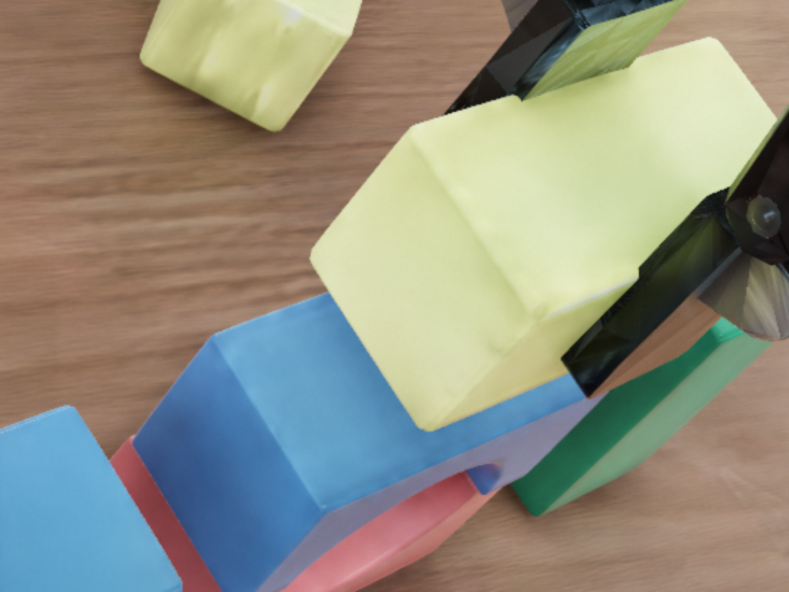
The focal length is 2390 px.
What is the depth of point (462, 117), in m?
0.290
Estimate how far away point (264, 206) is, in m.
0.419
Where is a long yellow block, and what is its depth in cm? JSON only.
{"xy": [576, 206], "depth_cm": 29.1}
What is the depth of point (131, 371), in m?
0.383
